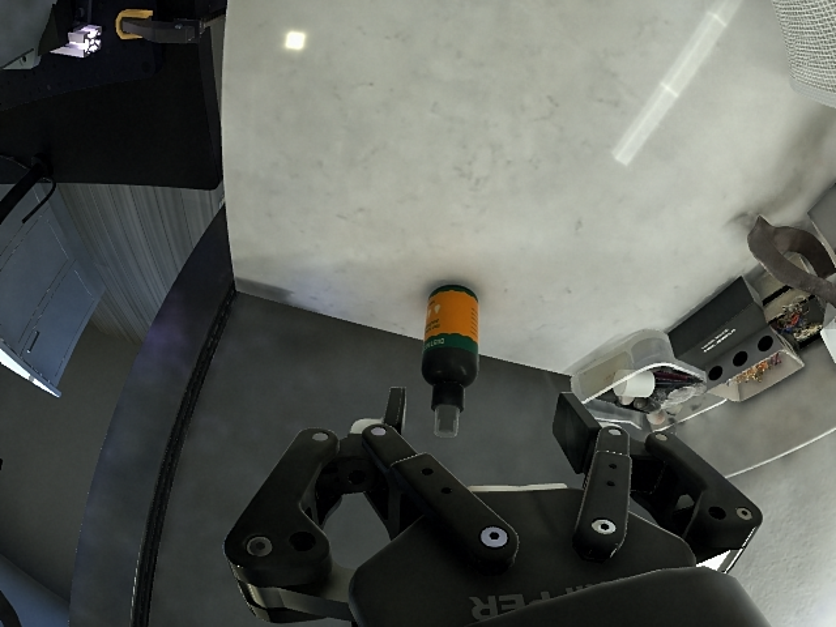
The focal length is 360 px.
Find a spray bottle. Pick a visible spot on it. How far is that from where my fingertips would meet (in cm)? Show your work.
Where the fingertips would meet: pixel (479, 403), depth ≈ 16.6 cm
Spray bottle: pixel (440, 362), depth ≈ 26.1 cm
Ahead = object depth − fingertip depth = 26.1 − 16.6 = 9.5 cm
Right of the fingertips ≈ -1.3 cm
Down from the fingertips ≈ -0.7 cm
Distance = √(ahead² + right² + down²) = √(9.5² + (-1.3)² + (-0.7)²) = 9.6 cm
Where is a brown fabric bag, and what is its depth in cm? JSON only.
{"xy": [771, 257], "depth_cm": 18.5}
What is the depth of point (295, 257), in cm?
29.8
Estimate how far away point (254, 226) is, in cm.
27.0
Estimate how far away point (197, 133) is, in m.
0.292
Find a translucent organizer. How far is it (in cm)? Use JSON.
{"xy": [656, 342], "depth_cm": 31.9}
